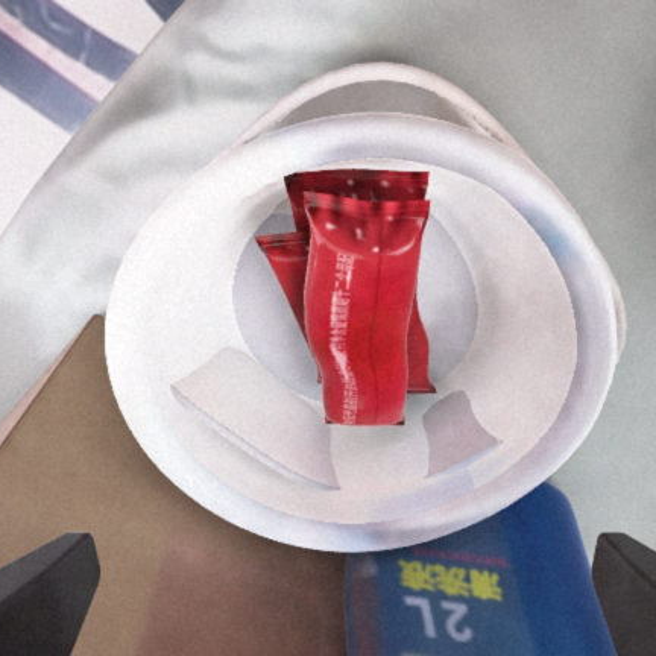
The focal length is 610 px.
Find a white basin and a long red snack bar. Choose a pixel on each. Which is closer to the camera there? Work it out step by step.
White basin: at (286, 432), depth ~ 29.4 cm
Long red snack bar: at (345, 348), depth ~ 23.7 cm
Compare the depths: 23.7 < 29.4
Closer to the camera: long red snack bar
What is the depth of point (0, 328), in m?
0.308
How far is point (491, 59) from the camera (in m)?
0.239
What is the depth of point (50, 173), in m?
0.266
